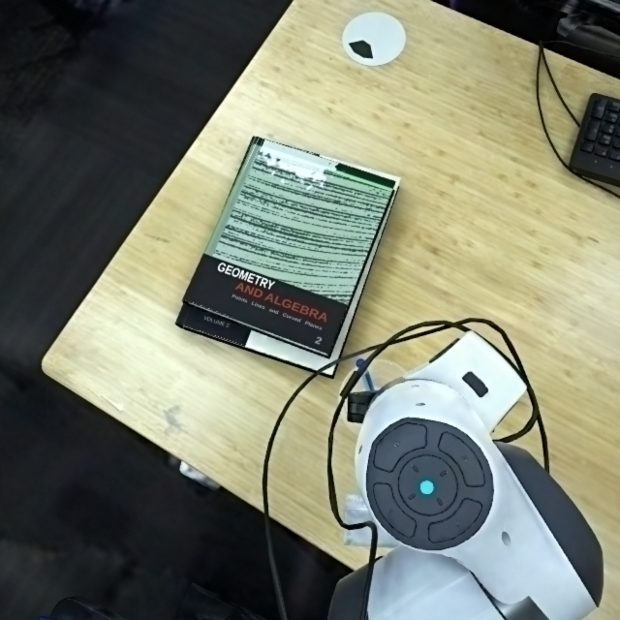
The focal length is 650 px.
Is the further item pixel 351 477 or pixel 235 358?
pixel 235 358

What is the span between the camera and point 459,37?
95.7 centimetres

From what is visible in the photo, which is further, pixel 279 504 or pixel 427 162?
pixel 427 162

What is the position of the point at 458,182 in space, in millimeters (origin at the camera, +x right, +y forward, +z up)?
(203, 893, 174)

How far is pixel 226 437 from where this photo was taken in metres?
0.819

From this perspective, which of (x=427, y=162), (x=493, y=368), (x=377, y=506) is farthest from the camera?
(x=427, y=162)

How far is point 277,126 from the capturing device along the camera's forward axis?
0.937 meters

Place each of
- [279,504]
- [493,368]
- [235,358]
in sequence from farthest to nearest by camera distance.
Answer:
[235,358], [279,504], [493,368]

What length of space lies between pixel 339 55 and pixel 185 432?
583mm

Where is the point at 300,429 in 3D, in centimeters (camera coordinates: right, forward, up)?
(-1.2, 81.6, -14.9)

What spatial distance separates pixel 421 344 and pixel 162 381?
338 mm

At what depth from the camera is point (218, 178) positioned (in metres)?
0.920

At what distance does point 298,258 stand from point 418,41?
1.314 ft

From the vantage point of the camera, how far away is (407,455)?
1.169ft

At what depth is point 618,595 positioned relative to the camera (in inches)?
29.10

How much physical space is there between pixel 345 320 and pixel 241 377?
0.153 meters

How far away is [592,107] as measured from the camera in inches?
35.00

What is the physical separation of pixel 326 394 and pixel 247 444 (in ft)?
0.383

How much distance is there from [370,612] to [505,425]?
0.449 m

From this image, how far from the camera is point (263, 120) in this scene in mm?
941

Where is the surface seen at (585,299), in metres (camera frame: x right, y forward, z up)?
(0.353, 0.835, 0.013)

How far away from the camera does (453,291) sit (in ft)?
2.792

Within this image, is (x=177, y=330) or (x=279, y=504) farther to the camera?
(x=177, y=330)
